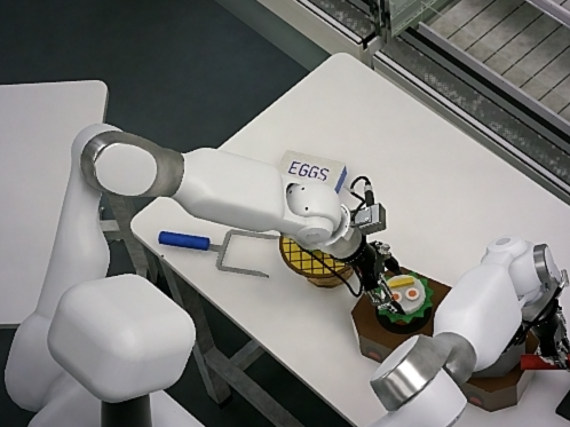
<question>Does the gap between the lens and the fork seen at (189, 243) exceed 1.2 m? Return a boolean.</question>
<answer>true</answer>
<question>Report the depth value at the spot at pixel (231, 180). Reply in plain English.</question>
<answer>From the lens, the spot at pixel (231, 180) is about 2.25 m away.</answer>
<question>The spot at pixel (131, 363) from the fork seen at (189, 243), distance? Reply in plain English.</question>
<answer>The spot at pixel (131, 363) and the fork seen at (189, 243) are 1.02 m apart.</answer>
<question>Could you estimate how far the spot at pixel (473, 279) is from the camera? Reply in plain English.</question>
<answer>The depth of the spot at pixel (473, 279) is 2.11 m.</answer>
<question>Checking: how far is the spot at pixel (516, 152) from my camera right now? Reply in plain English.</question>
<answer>The depth at the spot at pixel (516, 152) is 3.38 m.</answer>
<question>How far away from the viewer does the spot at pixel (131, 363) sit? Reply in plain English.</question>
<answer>The spot at pixel (131, 363) lies at roughly 1.81 m from the camera.</answer>
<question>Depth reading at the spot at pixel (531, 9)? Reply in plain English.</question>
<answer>The distance from the camera to the spot at pixel (531, 9) is 3.65 m.</answer>
